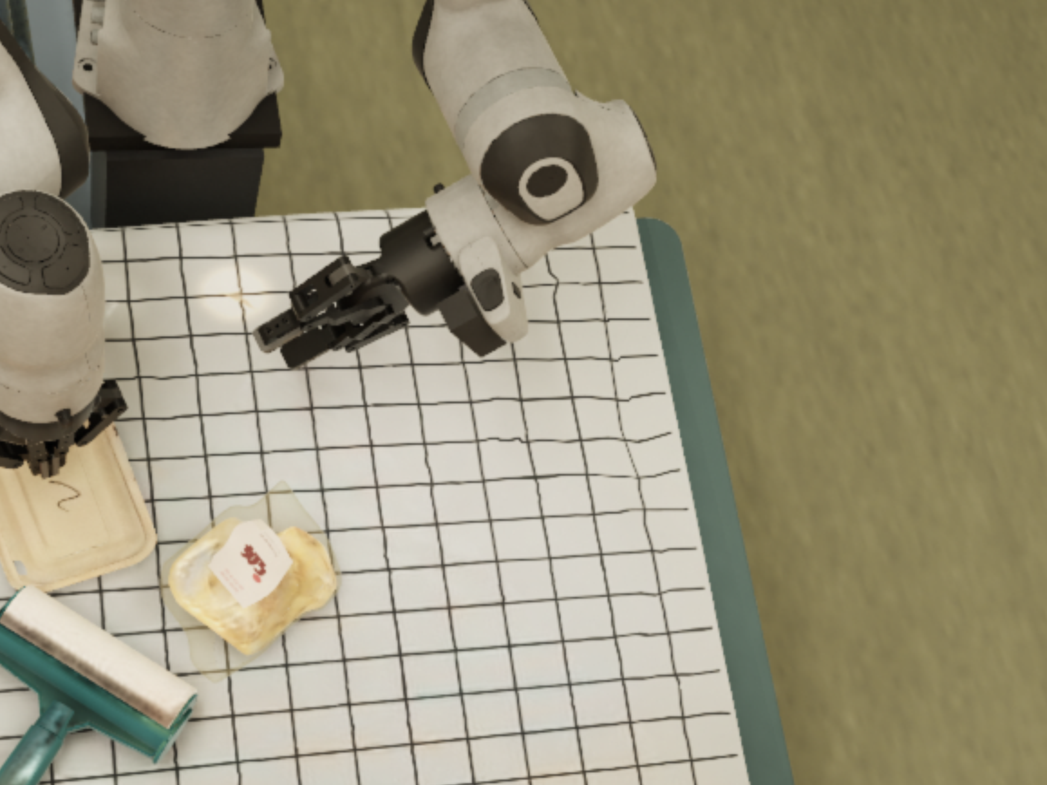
Q: Does the pastry bag have a width larger than 0.3 m?
A: No
Q: What depth would a depth sensor at the camera report for the pastry bag in m? Round it. Digits only.
A: 1.4
